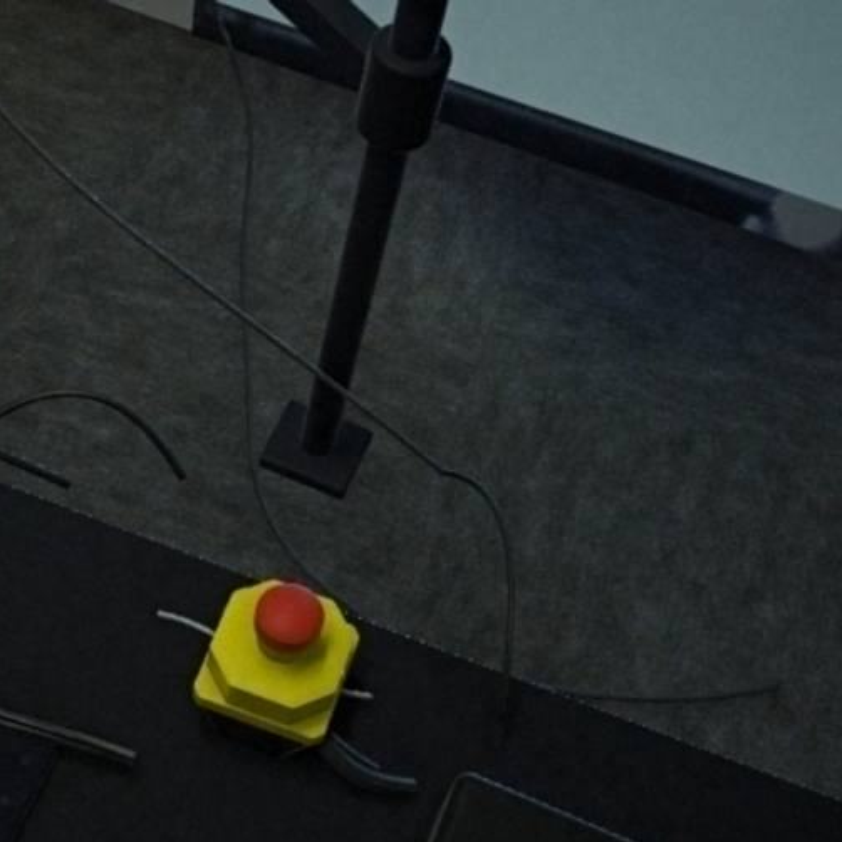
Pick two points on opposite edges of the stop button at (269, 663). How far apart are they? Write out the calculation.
Actual span ≈ 7.4 cm
Edges: (211, 642), (340, 690)
Span in pixels = √((340 - 211)² + (690 - 642)²) = 138 px
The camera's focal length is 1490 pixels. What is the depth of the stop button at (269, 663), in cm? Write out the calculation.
Distance = focal length · actual span / span in pixels = 1490 · 7.4 / 138 = 79.9 cm
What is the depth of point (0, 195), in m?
2.220
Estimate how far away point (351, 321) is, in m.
0.847
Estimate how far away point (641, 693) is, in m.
1.857
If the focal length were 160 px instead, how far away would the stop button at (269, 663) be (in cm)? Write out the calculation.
Distance = focal length · actual span / span in pixels = 160 · 7.4 / 138 = 8.6 cm
